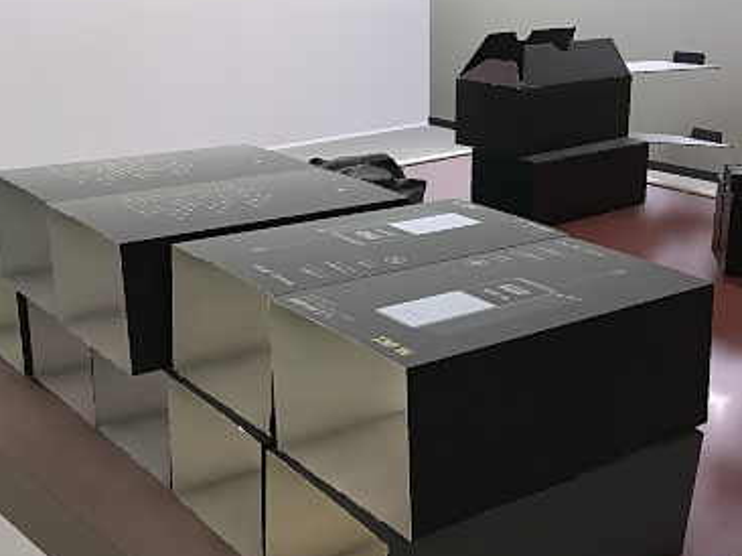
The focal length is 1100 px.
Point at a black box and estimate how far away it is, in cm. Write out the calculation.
Pixel: (517, 106)
Opposite edges: (581, 40), (590, 143)
Size in the image = √((590 - 581)² + (143 - 40)²) = 103 px
Physical size ≈ 11.2 cm
Depth = focal length × physical size / size in the image = 1100 × 11.2 / 103 = 119.6 cm
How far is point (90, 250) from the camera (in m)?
0.646
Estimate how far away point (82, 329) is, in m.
0.632
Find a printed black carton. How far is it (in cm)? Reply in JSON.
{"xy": [209, 283], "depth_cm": 57.6}
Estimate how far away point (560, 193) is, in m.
1.144
